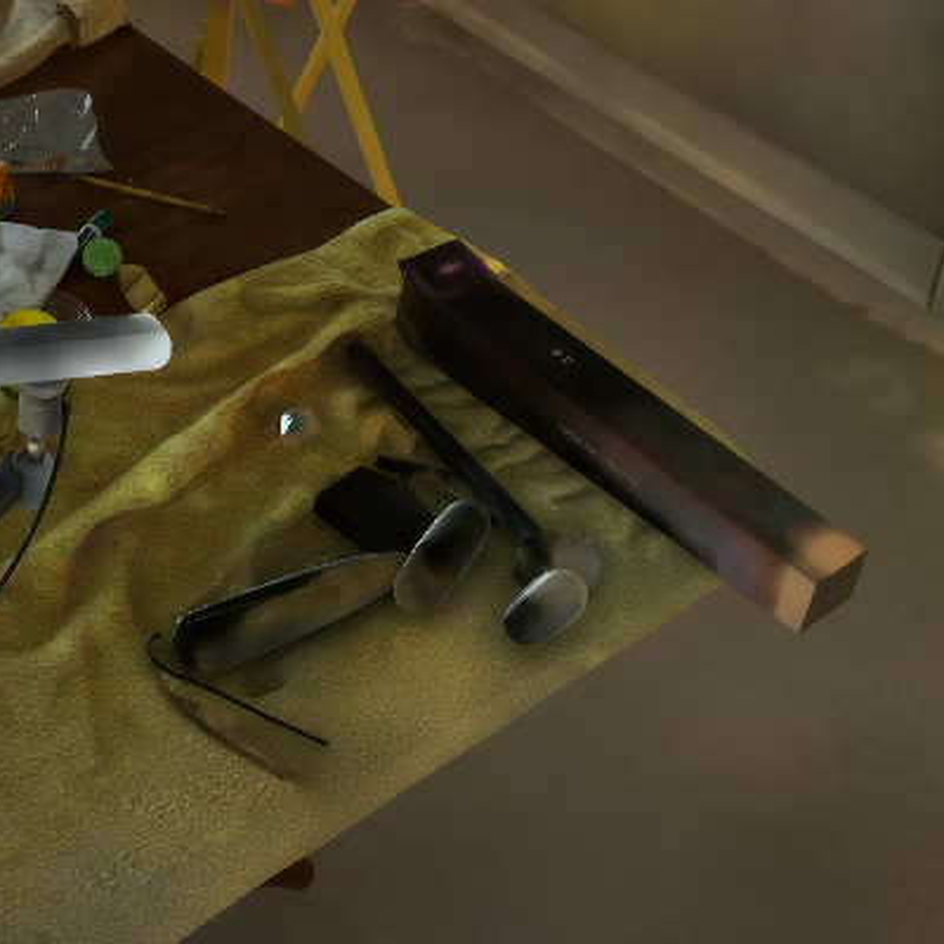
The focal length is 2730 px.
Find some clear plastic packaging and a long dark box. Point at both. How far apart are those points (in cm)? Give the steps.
Clear plastic packaging: pixel (46, 128), depth ≈ 292.1 cm
Long dark box: pixel (551, 409), depth ≈ 262.2 cm
Difference across the image ≈ 60.8 cm
Depth difference = 292.1 - 262.2 = 29.9 cm
Total distance = √(difference across the image² + depth difference²) = √(60.8² + 29.9²) = 67.8 cm
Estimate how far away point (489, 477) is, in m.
2.557
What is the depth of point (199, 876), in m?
2.187
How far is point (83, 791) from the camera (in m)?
2.231
